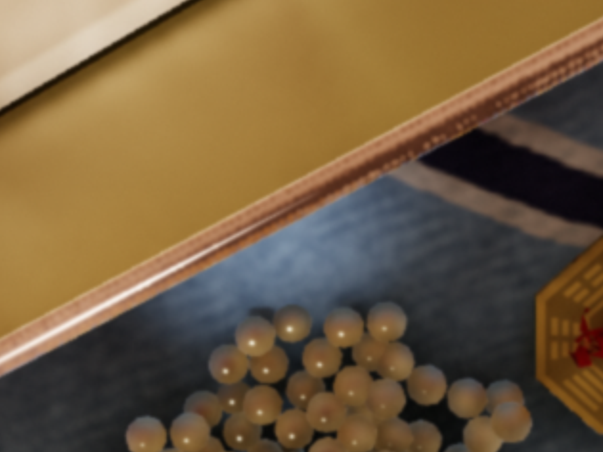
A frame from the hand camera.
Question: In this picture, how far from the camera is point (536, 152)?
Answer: 0.123 meters

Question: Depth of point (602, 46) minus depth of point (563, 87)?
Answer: -0.052 meters

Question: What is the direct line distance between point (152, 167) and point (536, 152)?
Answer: 0.049 meters

